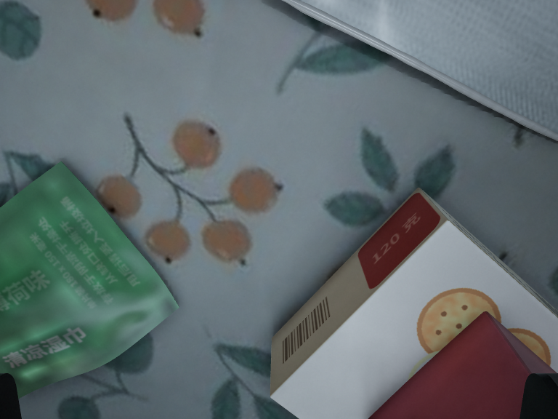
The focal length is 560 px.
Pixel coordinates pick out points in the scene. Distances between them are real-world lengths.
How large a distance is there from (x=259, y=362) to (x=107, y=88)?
0.472ft

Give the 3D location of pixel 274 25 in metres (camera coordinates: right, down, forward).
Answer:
(-0.002, -0.074, 0.226)

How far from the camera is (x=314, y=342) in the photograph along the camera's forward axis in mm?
223

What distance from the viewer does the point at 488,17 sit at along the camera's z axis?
0.222 m

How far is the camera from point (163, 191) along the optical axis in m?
0.247

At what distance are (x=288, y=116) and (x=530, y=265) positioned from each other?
13.0cm

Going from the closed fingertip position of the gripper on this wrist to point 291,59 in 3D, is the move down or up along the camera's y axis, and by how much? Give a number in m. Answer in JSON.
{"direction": "up", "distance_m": 0.095}

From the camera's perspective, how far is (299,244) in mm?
254

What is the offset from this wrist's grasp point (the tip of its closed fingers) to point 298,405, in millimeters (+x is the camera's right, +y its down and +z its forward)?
(9, 44, 123)

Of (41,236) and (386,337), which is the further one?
(41,236)

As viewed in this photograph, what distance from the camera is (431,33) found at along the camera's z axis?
222 mm

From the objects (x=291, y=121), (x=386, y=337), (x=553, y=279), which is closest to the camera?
(x=386, y=337)

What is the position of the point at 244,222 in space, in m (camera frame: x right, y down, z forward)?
(-0.015, 0.006, 0.251)

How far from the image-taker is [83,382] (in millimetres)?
276

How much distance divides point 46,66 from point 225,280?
0.119 meters

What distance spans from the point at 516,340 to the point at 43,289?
0.649ft

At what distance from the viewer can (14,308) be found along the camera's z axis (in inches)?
9.94

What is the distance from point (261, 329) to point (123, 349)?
6.6cm

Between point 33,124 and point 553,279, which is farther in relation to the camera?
point 553,279

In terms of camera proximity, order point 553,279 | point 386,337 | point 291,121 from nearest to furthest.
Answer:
point 386,337
point 291,121
point 553,279

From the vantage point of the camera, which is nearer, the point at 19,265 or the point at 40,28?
the point at 40,28

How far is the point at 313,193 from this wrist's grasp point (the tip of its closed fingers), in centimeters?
15.2

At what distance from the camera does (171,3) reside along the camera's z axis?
223 millimetres

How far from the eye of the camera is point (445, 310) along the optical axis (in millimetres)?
212

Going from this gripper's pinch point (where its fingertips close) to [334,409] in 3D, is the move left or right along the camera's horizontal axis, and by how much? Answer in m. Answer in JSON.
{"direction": "right", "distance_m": 0.024}

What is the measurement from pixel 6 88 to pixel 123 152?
53 millimetres

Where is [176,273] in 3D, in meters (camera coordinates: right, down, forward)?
(-0.047, 0.029, 0.259)
